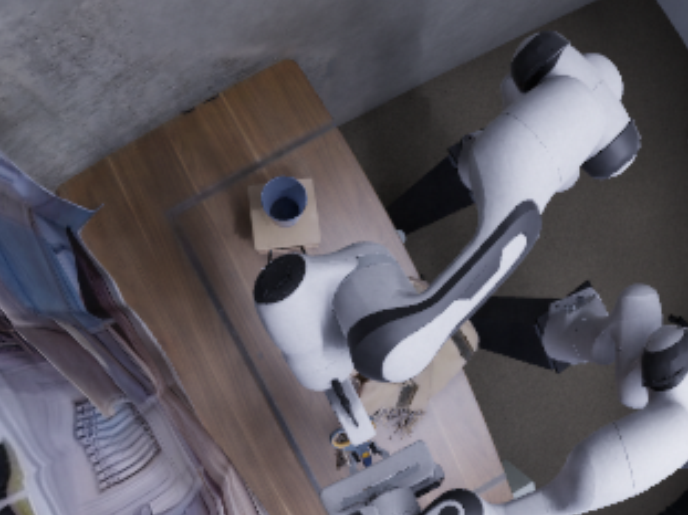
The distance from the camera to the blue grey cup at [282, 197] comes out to 1087 mm.
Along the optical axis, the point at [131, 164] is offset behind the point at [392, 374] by 667 mm.
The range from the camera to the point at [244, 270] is 1182 mm.
